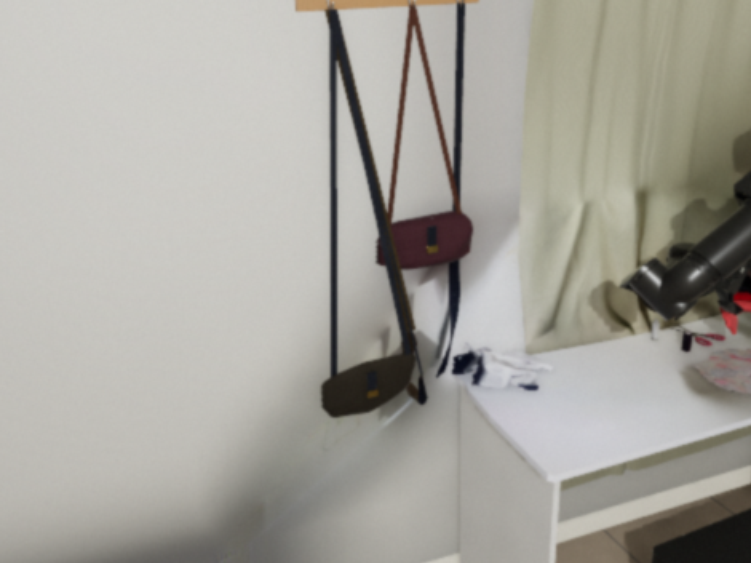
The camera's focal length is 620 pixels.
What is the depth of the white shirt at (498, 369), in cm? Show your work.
Real size: about 22.0 cm
Endpoints: (452, 361), (536, 376)
Size in pixels = sqrt((536 - 452)^2 + (376 - 361)^2) = 85 px
Distance from the camera = focal length * real size / size in pixels = 620 * 22.0 / 85 = 160.5 cm
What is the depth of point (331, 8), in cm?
133.9
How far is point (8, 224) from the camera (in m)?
1.315
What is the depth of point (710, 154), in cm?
180.3
